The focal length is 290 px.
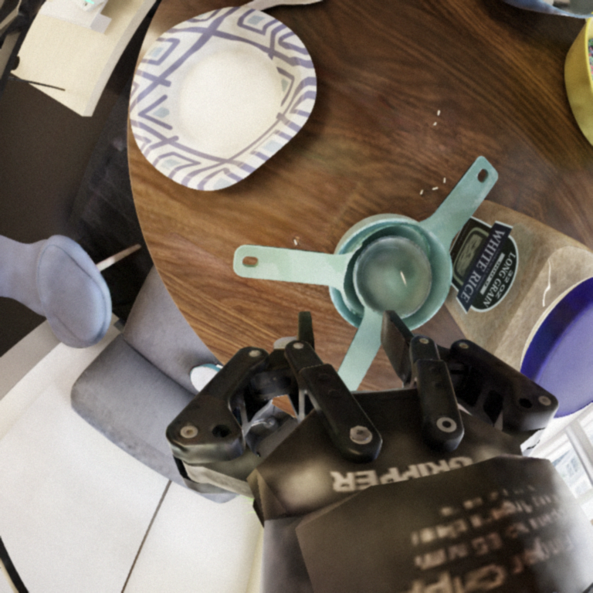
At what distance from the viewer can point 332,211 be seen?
0.786 ft

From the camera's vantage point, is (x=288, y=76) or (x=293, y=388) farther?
(x=288, y=76)

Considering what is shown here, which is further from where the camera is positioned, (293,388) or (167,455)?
(167,455)

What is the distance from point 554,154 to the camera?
178 millimetres

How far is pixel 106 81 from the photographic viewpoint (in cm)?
41.5

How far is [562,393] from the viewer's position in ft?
0.372

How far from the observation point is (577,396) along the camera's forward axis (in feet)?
0.373

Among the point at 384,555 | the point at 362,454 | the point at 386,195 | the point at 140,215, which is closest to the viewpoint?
the point at 384,555

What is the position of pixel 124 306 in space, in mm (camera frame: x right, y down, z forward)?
(-1108, 67, 1677)

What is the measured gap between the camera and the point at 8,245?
99.8 cm

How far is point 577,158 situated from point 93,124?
75.00 inches

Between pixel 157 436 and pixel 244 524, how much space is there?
74.9 cm

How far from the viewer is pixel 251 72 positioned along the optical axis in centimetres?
19.0

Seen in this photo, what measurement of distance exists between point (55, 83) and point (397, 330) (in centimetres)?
83.4

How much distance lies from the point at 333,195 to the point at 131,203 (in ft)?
4.959

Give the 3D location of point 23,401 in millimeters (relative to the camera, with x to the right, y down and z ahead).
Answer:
(-1333, 515, 930)

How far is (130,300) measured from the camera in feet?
5.403

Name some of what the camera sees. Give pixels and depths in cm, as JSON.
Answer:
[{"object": "teal utensil", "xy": [381, 273], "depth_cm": 24.2}, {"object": "chair", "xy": [69, 281], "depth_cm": 109.5}]
